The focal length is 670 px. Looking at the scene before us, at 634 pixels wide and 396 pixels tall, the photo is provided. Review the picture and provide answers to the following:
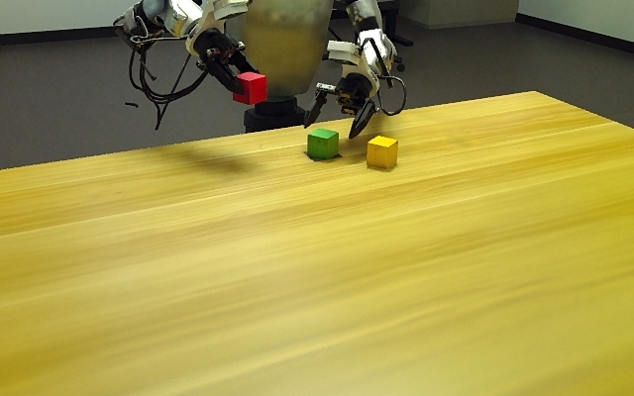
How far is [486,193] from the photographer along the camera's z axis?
101.9 cm

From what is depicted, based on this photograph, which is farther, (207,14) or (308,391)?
(207,14)

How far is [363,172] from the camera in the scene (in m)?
1.082

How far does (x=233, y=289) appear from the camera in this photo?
77.1cm

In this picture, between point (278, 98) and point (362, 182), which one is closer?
point (362, 182)

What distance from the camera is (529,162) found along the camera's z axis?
1.132m

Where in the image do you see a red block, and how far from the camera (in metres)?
[257, 88], 1.057 metres

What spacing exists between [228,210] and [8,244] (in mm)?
289

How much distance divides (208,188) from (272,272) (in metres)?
0.262

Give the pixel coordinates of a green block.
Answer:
(327, 141)

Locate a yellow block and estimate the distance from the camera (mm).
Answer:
(385,157), 1087 mm

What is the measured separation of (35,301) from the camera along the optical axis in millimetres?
743

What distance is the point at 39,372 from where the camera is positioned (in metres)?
0.638

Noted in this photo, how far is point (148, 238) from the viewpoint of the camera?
2.876 feet

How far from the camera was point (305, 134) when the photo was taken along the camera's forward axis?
1.239m

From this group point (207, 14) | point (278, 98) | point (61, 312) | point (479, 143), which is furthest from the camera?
point (278, 98)

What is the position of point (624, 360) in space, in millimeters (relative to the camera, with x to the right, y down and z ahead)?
(308, 163, 669)

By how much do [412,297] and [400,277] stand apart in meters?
0.042

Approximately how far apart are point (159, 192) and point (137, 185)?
46mm

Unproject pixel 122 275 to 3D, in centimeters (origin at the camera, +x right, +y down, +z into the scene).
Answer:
(-23.2, 9.3, 79.4)
